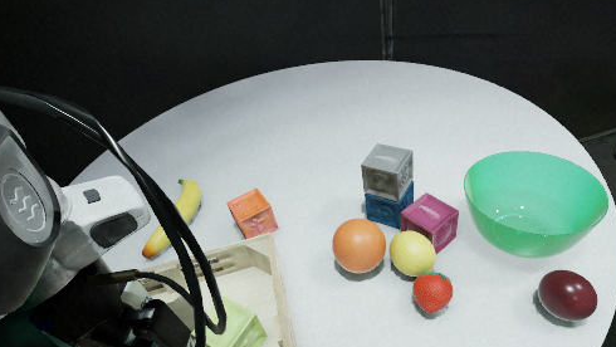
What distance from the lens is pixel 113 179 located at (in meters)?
0.312

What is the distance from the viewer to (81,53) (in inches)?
42.62

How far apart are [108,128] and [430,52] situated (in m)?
1.131

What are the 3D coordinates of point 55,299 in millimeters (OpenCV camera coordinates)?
(-181, 91, 262)

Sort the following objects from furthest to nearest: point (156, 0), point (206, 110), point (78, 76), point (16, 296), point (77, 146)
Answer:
point (77, 146) → point (78, 76) → point (156, 0) → point (206, 110) → point (16, 296)

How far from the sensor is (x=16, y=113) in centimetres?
115.2

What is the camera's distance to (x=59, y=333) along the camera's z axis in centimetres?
27.3

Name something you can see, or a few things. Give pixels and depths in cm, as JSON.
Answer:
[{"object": "yellow toy lemon", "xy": [411, 250], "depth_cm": 44.7}, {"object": "blue cube", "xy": [380, 208], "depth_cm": 53.4}, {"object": "green bowl", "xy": [503, 196], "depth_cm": 52.8}, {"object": "orange cube", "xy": [259, 214], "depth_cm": 55.2}, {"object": "small red fruit", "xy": [433, 297], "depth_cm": 40.9}, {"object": "dark red fruit", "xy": [568, 288], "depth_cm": 37.5}]

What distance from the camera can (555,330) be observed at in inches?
15.51

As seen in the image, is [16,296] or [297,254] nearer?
[16,296]

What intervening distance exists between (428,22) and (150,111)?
96.7 cm

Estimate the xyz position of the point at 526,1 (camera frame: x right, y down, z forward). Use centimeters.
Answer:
(73.7, -57.9, 123.5)

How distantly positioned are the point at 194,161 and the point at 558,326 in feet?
2.212

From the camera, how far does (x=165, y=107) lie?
1.229 meters

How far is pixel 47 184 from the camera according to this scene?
0.211 m

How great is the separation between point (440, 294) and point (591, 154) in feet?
5.574

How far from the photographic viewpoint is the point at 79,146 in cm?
125.6

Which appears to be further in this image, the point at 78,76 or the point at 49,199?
the point at 78,76
